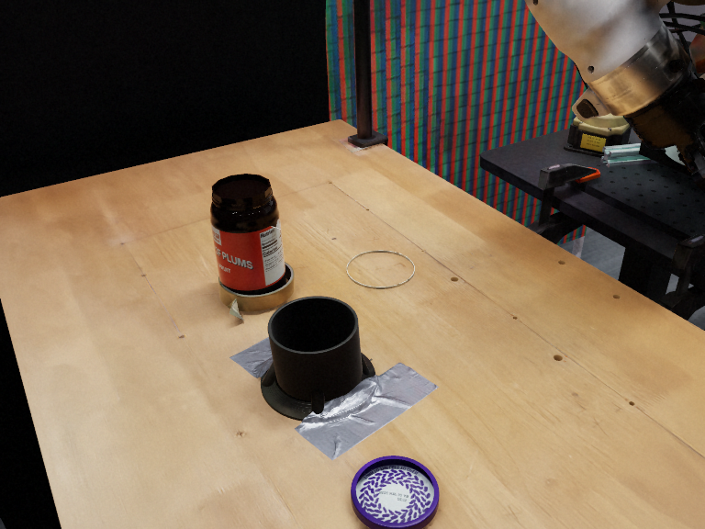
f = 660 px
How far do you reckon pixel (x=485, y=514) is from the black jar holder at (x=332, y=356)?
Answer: ~169 mm
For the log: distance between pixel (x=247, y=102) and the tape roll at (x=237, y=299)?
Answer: Around 638 mm, point to point.
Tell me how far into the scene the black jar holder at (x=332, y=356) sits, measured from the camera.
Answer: Its depth is about 549 mm.
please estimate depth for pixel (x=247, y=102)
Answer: That's 1228 mm.
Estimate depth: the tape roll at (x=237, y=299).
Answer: Looks like 693 mm.
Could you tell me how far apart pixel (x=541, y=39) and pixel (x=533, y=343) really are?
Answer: My estimate is 1241 mm.
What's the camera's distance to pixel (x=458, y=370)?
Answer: About 617 mm from the camera.
